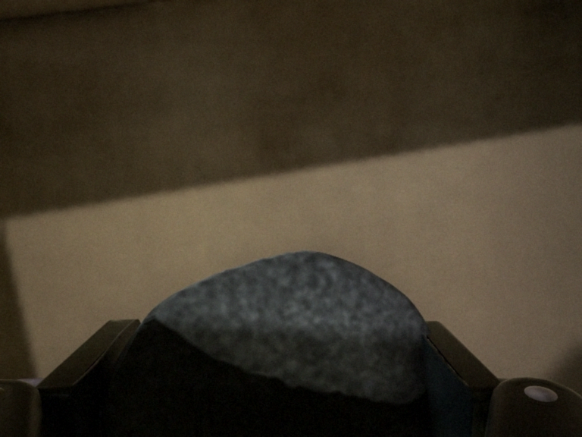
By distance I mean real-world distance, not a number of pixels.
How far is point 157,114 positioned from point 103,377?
9.4 centimetres

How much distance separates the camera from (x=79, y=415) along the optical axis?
0.077 meters

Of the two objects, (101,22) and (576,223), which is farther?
(576,223)

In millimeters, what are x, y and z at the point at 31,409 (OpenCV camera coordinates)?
(-32, 24, 62)

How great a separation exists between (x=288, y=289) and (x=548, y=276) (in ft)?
0.413

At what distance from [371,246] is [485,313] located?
0.049m

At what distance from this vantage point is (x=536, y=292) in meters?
0.179

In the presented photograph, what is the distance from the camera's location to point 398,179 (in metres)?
0.169

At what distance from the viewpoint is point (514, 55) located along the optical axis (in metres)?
0.170

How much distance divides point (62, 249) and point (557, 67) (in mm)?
177

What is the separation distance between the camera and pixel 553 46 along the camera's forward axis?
0.563ft

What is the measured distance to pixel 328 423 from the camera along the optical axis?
3.49 inches

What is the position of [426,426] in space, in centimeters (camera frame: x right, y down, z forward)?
(2.6, 3.9, 9.3)

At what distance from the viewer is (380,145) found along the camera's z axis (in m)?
0.167

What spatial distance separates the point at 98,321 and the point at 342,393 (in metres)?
0.100

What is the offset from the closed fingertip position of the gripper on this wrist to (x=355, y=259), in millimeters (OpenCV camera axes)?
(25, -17, 52)

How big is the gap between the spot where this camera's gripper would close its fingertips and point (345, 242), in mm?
60

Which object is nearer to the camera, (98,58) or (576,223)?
(98,58)

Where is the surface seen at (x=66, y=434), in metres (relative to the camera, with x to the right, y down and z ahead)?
(-0.034, 0.033, 0.075)

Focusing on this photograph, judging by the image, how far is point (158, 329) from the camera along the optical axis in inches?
3.32

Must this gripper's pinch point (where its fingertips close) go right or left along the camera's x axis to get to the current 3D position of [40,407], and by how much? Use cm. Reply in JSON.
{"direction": "left", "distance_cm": 3.0}

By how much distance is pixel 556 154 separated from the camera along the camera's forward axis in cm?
17.5

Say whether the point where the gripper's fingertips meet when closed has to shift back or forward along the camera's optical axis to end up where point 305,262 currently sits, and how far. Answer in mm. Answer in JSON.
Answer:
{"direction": "back", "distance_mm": 20}
